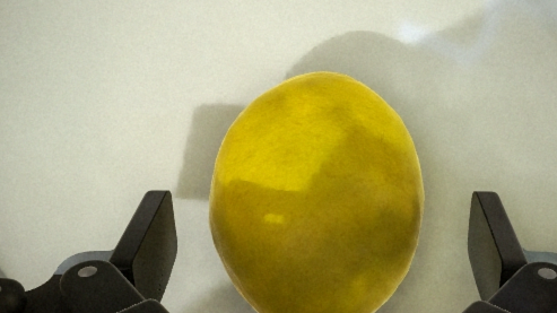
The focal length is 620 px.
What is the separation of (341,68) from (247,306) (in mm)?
95

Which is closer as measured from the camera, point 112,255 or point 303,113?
point 112,255

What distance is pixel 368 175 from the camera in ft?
0.537

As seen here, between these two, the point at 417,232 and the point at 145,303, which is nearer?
the point at 145,303

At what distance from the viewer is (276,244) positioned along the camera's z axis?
0.529 feet

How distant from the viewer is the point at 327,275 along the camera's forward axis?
16.2 centimetres

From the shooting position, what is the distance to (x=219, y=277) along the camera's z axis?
0.218 metres

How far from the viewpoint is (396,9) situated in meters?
0.240

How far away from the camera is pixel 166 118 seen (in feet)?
0.774

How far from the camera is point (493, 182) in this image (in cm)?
21.7

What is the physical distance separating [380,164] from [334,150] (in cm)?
1.3

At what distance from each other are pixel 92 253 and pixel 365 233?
0.225 ft

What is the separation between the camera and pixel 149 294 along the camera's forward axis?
0.158 m

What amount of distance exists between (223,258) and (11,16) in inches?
5.44

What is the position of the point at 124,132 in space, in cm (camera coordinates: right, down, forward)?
(-5.7, -0.9, 23.6)

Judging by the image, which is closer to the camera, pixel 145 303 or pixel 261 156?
pixel 145 303

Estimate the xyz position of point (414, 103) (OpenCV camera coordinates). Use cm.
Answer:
(5.1, -2.0, 22.9)
